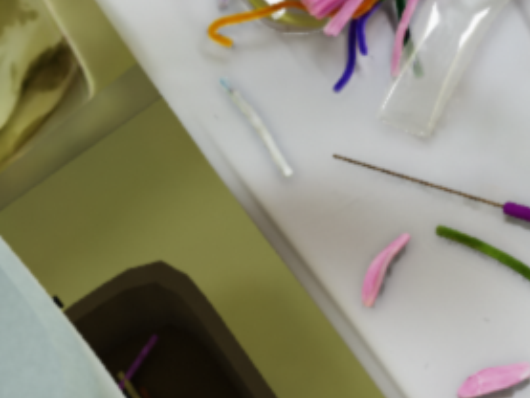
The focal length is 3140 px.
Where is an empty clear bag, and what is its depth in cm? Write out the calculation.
Pixel: (429, 48)
Edge pixels: (421, 12), (476, 46)
Span in pixels = sqrt((476 - 421)^2 + (46 - 12)^2) = 65 px
Real span: about 4.9 cm
Distance from the camera = focal length * real span / span in pixels = 3140 * 4.9 / 65 = 236.7 cm
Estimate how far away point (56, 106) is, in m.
2.71
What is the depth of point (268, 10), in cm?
223.7
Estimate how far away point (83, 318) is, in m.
2.81
